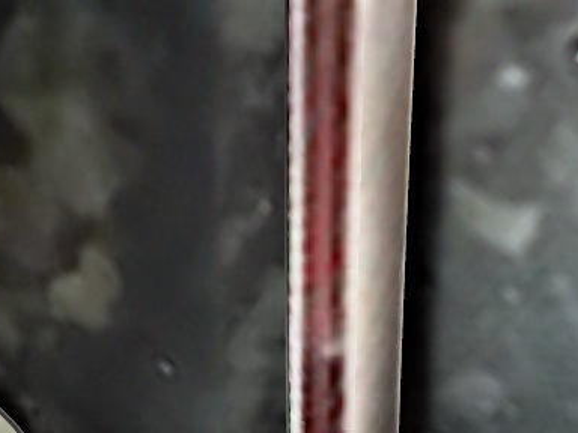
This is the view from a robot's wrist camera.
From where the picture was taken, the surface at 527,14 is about 0.091 meters away.
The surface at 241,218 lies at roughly 0.116 meters from the camera.
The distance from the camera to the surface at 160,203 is 0.121 meters.
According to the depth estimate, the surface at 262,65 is 0.106 meters from the camera.
